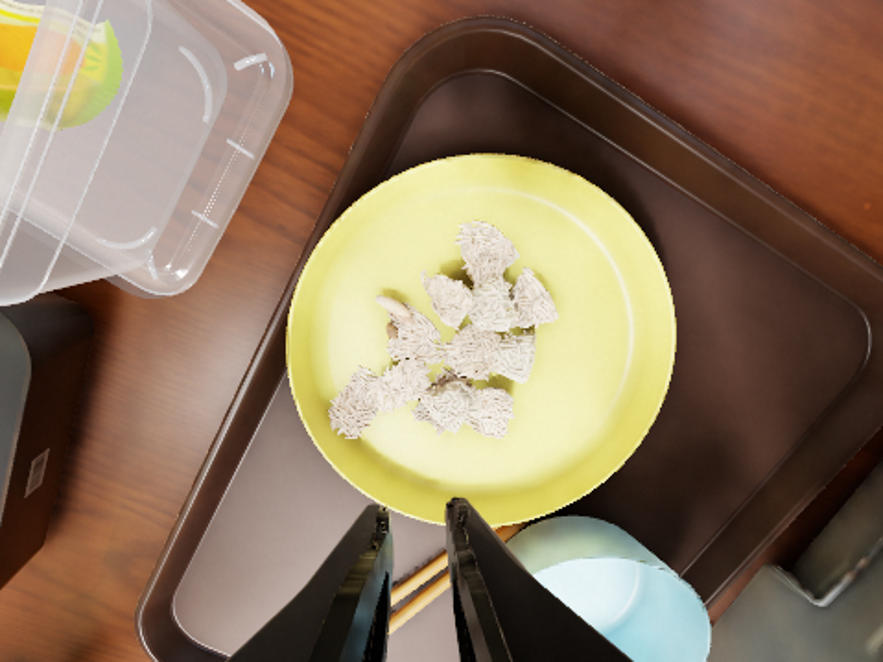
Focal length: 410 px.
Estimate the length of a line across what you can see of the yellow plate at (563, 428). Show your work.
Real size ≈ 18.8 cm
Edges: (343, 477), (617, 203)
Apparent size = √((617 − 343)² + (477 − 203)²) = 387 px
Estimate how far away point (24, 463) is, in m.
0.20
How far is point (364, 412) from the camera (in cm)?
21.8
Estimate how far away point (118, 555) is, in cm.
25.9
